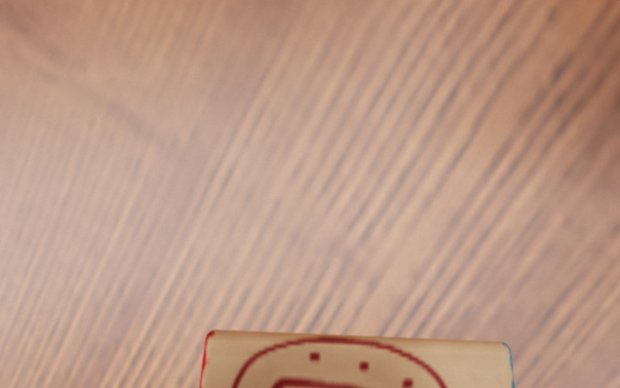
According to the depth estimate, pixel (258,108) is 16.1 centimetres from the camera.
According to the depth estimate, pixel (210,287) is 17.7 centimetres from the camera.
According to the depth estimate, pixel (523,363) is 16.6 centimetres from the camera.
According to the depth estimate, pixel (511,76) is 14.8 centimetres from the camera.
